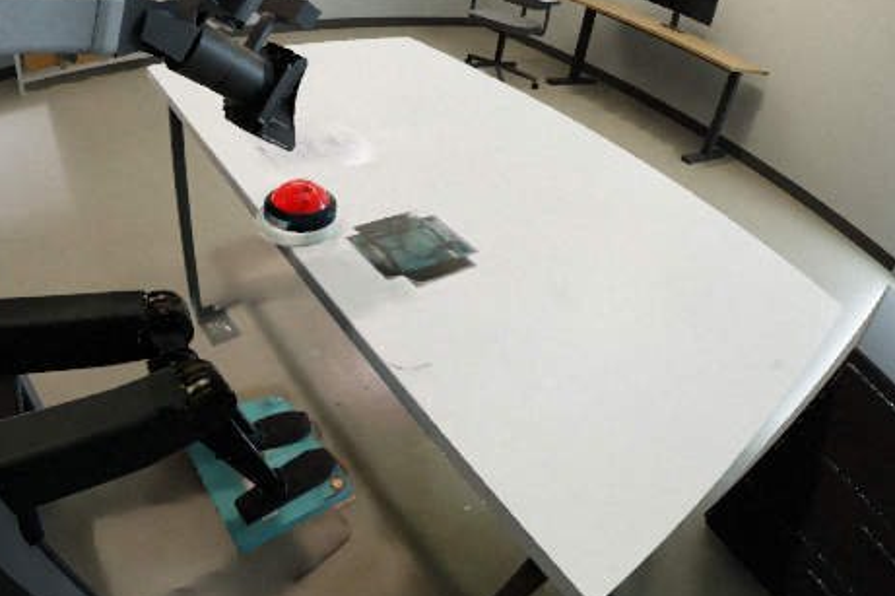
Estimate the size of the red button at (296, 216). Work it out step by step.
True size ≈ 9.2 cm
Edge pixels: (296, 179), (296, 246)
Size in pixels = 246 − 179 = 67 px
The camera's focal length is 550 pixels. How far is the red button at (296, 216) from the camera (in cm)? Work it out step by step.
Distance from the camera = focal length × true size / size in pixels = 550 × 9.2 / 67 = 75.5 cm
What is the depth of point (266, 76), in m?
0.53
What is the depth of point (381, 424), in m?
1.42
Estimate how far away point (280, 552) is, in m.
1.12
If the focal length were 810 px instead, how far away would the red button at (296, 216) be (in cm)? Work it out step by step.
Distance from the camera = focal length × true size / size in pixels = 810 × 9.2 / 67 = 111.2 cm
